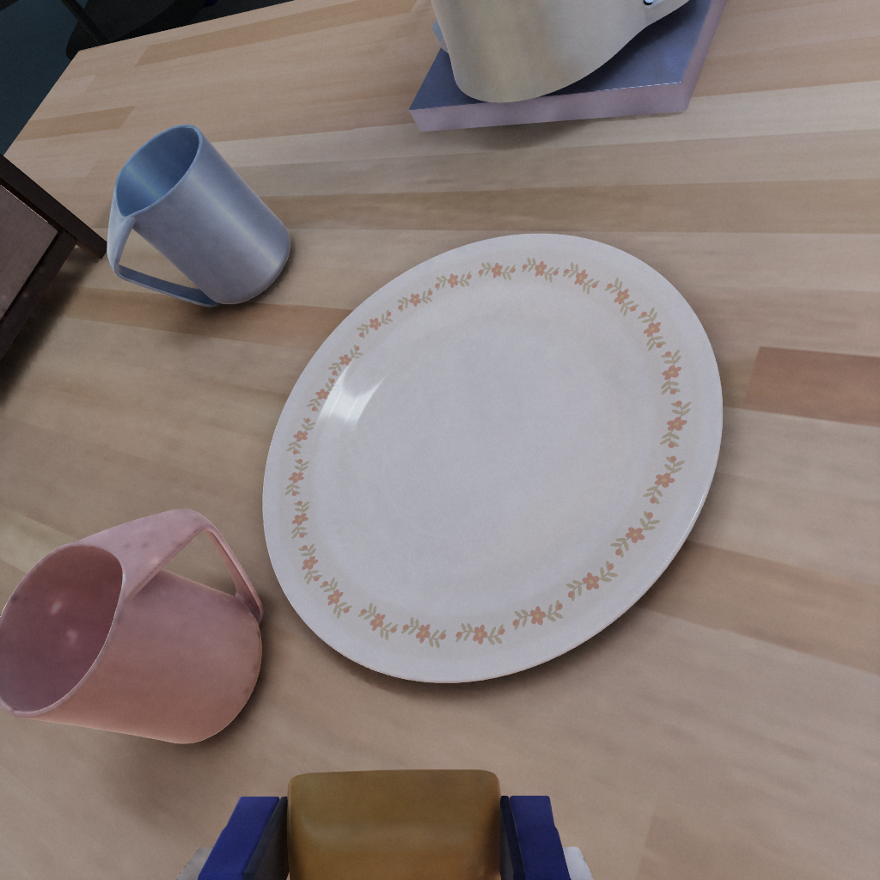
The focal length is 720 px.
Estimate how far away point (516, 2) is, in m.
0.410
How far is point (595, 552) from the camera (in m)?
0.319
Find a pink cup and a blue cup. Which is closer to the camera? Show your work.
Pink cup: at (77, 629), depth ≈ 37.0 cm
Blue cup: at (204, 204), depth ≈ 47.0 cm
Comparison: 37.0 < 47.0
Answer: pink cup
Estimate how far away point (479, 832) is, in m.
0.164
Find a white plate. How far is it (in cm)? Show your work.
Position in the image: (403, 522)
Opposite edges: (316, 634), (668, 281)
Apparent size = √((668 - 316)² + (634 - 281)²) = 499 px
Actual size ≈ 24.9 cm
Depth = focal length × actual size / apparent size = 720 × 24.9 / 499 = 35.9 cm
